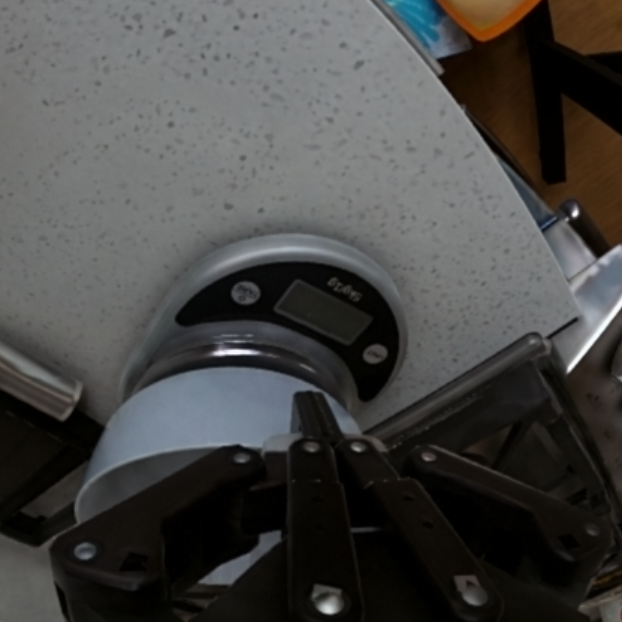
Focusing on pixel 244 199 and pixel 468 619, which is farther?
pixel 244 199

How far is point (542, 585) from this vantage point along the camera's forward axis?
0.091 m

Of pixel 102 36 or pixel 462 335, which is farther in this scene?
pixel 462 335

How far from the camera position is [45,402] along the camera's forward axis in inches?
11.34

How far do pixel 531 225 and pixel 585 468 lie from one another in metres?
0.243

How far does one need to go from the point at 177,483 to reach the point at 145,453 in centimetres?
10.9

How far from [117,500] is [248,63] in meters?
0.270

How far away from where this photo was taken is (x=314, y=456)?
12.1cm

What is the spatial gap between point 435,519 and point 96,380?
290mm

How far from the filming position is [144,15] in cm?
18.5

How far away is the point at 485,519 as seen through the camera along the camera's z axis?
11.2 centimetres

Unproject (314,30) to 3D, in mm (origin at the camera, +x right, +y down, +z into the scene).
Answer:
(6, -125, 201)

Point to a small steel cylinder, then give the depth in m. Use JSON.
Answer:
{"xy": [2, 353], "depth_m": 0.270}

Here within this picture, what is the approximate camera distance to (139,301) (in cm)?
28.5

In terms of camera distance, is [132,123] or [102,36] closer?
[102,36]

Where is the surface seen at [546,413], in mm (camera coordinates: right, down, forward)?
(167, 66, 321)

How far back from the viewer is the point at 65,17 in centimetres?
17.8

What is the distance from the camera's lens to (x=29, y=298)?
271 mm
